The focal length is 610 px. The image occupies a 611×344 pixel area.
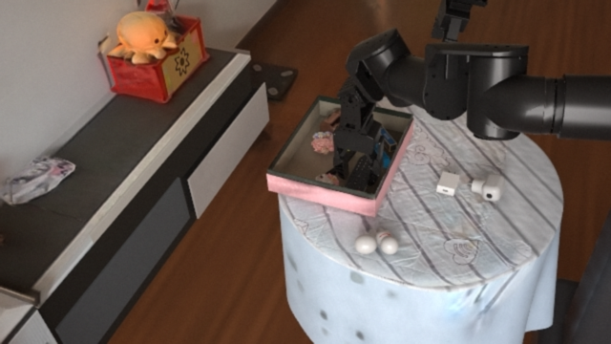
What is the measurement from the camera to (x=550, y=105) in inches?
30.12

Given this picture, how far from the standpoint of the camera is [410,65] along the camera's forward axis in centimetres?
97.1

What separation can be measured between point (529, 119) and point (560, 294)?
3.247 feet

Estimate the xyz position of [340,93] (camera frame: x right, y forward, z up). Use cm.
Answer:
(6.4, 110.9, 14.4)

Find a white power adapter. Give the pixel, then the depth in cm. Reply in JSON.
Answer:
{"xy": [446, 182], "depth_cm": 127.2}

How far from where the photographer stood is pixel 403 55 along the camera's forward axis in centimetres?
102.8

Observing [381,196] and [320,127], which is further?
[320,127]

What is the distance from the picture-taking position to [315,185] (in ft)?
4.083

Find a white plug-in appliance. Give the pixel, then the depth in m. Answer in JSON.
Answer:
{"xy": [495, 185], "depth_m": 1.230}

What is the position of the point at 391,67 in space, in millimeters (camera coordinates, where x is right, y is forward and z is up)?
(145, 1021, 176)

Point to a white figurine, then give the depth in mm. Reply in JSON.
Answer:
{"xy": [369, 245], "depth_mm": 1144}

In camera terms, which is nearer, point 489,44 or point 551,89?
point 551,89

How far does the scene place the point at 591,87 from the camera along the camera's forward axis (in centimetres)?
75.2

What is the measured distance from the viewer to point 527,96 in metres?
0.775

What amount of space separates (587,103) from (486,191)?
503mm

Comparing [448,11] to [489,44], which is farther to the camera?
[448,11]

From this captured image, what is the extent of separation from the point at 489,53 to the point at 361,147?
1.420 feet

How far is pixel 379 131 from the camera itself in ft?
3.967

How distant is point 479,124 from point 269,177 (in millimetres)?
548

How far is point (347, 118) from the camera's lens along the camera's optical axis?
113.6cm
